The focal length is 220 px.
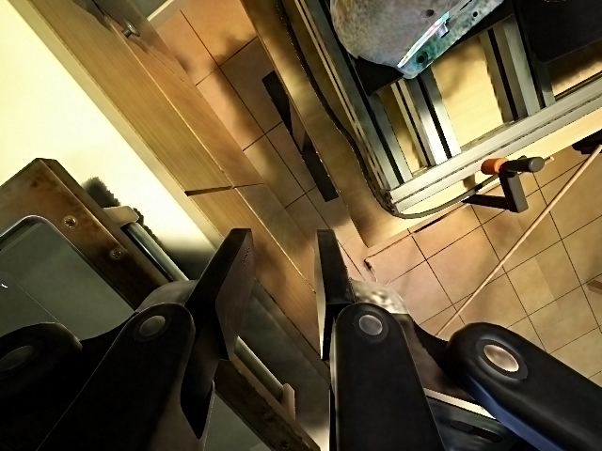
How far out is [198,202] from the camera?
265 mm

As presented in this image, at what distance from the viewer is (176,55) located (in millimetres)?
990

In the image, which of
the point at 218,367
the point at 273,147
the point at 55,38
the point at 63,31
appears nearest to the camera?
the point at 218,367

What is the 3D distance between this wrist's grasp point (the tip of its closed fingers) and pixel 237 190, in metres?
0.419

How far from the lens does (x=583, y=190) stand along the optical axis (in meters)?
1.198

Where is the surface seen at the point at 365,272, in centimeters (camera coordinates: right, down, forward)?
(37.4, 27.0, 125.1)

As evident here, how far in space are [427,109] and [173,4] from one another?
1.223 meters

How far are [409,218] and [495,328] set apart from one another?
37.1cm

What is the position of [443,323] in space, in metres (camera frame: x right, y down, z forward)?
(0.889, 0.613, 1.343)

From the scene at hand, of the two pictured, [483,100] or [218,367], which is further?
[483,100]

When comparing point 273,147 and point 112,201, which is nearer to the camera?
point 112,201

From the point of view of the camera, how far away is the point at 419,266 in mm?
1256

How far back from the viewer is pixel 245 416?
0.637 feet

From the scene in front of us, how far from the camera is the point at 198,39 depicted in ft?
3.217

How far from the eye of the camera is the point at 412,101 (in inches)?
12.18

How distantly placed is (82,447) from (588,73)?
63.3 centimetres

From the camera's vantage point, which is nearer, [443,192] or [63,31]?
[63,31]

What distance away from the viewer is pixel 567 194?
119.9cm

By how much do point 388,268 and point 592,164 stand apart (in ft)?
4.000

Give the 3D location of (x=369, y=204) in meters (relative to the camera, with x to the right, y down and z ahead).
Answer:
(0.121, -0.038, 0.383)

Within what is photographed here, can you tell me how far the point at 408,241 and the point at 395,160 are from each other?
1.026m

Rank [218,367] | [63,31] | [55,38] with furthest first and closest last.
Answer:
[63,31] > [55,38] > [218,367]

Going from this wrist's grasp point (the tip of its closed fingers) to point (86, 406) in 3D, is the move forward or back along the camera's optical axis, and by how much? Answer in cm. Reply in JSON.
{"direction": "back", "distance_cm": 5.7}

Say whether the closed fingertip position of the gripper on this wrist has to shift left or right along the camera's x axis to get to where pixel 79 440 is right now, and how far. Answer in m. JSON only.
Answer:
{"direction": "left", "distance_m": 0.018}

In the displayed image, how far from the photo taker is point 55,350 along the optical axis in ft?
0.114

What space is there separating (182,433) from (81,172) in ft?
0.905

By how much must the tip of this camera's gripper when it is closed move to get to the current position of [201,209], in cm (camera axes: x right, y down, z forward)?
(-11.5, -3.0, 17.9)
